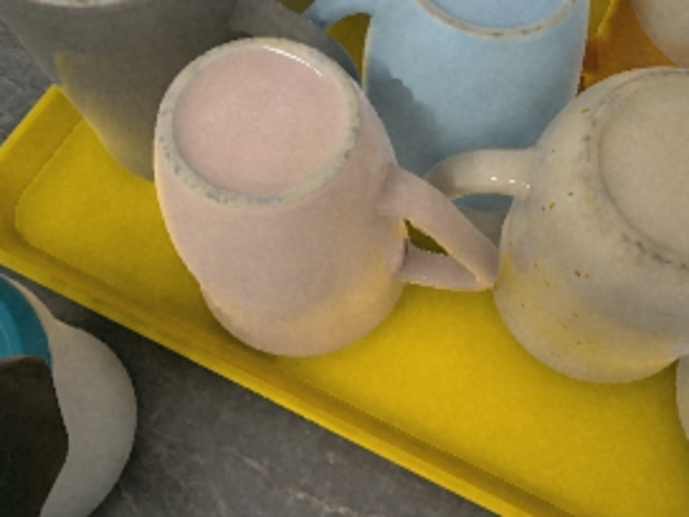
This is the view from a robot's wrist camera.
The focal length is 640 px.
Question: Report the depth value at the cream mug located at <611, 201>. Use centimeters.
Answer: The cream mug located at <611, 201> sits about 17.7 cm away.

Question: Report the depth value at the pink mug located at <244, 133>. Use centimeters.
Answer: The pink mug located at <244, 133> sits about 16.9 cm away.

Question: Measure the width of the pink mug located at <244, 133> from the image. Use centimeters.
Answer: About 7.7 cm.

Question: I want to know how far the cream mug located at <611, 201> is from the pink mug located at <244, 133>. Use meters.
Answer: My estimate is 0.101 m.

